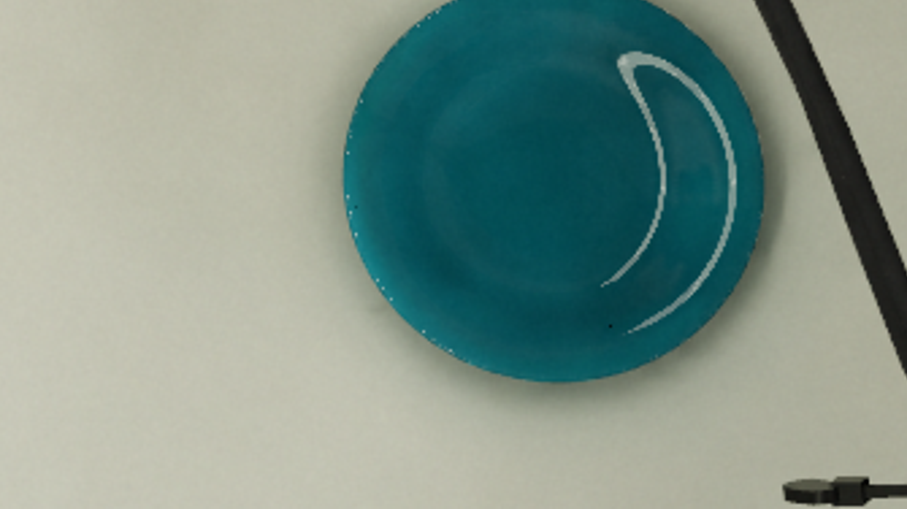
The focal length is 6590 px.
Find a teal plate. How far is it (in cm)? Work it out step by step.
Location: (610, 236)
Edges: (344, 180), (762, 180)
Size in pixels = 762 - 344 = 418 px
Actual size ~ 9.9 cm
Depth = focal length * actual size / size in pixels = 6590 * 9.9 / 418 = 156.1 cm
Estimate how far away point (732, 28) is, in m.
1.586
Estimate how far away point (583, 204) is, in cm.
156.4
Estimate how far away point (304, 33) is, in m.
1.580
